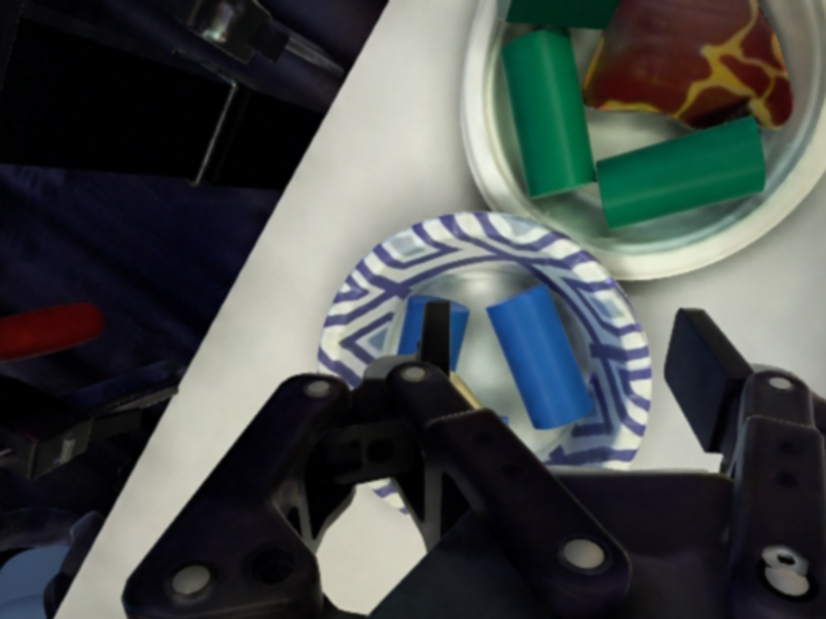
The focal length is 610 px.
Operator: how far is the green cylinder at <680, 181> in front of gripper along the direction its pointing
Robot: 87 mm
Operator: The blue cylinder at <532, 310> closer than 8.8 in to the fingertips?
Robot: Yep
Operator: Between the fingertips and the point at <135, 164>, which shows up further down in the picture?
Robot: The fingertips
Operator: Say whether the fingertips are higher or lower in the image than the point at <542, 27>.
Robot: Lower
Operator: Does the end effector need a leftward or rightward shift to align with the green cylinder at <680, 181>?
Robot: Right
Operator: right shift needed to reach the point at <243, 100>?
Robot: Nope
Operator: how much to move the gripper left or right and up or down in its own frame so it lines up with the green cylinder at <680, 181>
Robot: Right by 58 mm; up by 21 mm
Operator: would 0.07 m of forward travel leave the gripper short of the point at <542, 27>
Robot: Yep
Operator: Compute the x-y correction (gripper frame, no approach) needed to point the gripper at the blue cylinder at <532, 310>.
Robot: Right by 4 mm; down by 32 mm
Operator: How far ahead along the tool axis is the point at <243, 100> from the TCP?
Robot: 312 mm
